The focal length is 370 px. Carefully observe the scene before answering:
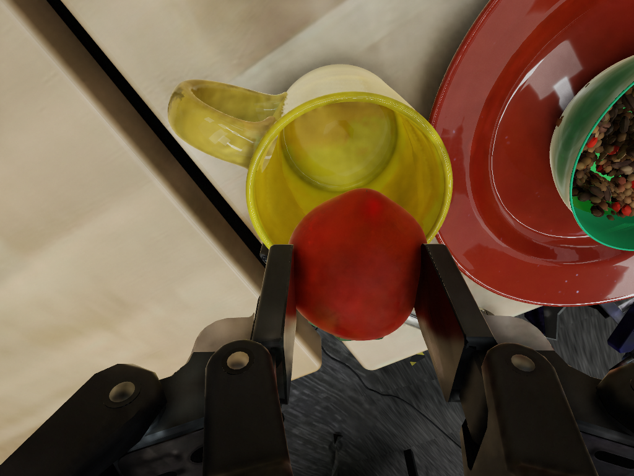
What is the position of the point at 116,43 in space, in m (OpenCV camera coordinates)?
(-0.116, -0.113, 0.213)

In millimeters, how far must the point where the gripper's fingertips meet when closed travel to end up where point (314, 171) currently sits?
145

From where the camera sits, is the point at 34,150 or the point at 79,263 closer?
the point at 34,150

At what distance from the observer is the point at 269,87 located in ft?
0.74

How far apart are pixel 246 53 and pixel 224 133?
9.9 cm

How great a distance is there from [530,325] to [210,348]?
0.07 metres

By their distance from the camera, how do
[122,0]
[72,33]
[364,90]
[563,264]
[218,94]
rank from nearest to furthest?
[364,90] → [218,94] → [122,0] → [72,33] → [563,264]

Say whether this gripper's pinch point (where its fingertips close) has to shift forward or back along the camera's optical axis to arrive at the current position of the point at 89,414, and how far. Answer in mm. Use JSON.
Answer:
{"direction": "back", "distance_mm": 54}

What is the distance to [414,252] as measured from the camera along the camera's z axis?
0.10m

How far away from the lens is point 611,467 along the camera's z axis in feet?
0.21

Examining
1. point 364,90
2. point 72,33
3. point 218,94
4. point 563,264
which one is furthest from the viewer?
point 563,264

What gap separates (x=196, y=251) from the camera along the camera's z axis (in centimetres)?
29.0

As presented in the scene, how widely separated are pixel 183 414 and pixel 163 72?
217 millimetres

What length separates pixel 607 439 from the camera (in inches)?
2.39

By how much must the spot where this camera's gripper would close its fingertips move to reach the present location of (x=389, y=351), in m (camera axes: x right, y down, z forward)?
(0.058, 0.098, 0.240)

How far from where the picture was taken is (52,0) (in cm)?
26.4

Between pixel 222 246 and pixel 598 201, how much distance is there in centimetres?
26.0

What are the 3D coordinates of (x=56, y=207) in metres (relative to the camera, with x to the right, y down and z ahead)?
(-0.190, -0.022, 0.268)

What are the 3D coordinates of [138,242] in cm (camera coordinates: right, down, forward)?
(-13.8, 0.4, 28.5)

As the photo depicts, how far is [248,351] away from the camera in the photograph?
0.07 meters

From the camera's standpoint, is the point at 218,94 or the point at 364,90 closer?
the point at 364,90

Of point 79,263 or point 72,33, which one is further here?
point 79,263

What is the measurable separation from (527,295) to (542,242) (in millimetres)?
42

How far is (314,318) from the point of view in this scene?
0.347 feet

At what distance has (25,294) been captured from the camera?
1.022 feet

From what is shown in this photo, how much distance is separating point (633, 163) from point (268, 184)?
22.3 centimetres

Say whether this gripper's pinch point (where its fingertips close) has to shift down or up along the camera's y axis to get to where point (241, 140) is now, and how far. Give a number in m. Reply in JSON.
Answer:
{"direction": "up", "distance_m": 0.049}
